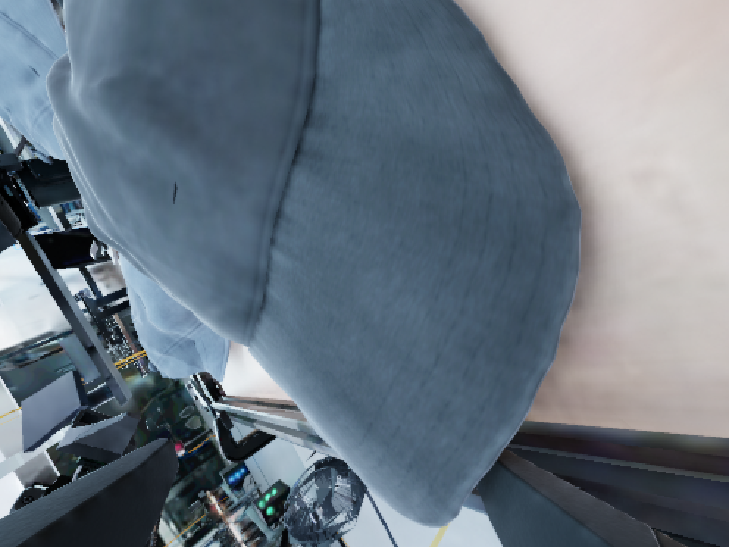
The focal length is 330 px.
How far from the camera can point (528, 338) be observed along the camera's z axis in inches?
2.49

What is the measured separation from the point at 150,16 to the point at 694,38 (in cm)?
9.9

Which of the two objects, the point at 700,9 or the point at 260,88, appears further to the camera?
the point at 260,88

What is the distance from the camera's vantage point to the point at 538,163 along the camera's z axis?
68 mm

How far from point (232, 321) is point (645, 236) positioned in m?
0.103

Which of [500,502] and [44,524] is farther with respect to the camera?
[500,502]

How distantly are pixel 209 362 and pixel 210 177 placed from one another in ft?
0.791

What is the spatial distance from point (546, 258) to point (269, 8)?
3.16 inches

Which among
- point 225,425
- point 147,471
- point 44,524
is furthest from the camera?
point 225,425

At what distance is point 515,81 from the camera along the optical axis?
0.074 m

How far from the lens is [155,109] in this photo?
7.4 centimetres

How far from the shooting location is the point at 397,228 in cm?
7.1

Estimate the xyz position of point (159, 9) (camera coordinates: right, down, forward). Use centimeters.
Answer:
(-4.6, -5.6, 7.6)

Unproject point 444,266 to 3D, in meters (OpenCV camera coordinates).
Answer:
(0.015, 0.000, 0.069)

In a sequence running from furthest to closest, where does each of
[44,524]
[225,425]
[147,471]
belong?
[225,425] → [147,471] → [44,524]

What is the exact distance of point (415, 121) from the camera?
2.87 inches

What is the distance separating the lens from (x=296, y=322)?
82 millimetres

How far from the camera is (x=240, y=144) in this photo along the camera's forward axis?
78mm

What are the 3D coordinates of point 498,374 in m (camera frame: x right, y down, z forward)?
(0.025, 0.021, 0.064)

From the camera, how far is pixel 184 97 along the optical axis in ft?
0.250

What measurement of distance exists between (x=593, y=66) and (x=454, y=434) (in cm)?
7.2

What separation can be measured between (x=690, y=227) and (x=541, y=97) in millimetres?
35

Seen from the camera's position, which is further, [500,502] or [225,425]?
[225,425]
